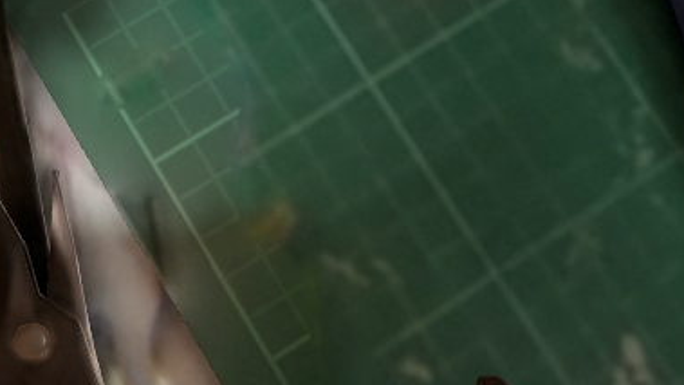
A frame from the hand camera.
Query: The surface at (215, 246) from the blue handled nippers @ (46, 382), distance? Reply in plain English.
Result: It's about 42 mm.
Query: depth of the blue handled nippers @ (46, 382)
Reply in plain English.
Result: Estimated at 135 mm.
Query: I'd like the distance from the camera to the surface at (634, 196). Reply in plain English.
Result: It's 158 mm away.
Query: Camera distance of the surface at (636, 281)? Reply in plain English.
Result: About 157 mm.
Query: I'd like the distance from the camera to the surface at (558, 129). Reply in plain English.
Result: It's roughly 158 mm from the lens.
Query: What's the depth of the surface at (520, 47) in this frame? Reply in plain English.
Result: Looks like 158 mm.
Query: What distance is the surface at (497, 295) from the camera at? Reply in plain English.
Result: 154 mm, roughly.
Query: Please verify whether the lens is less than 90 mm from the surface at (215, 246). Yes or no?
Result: no
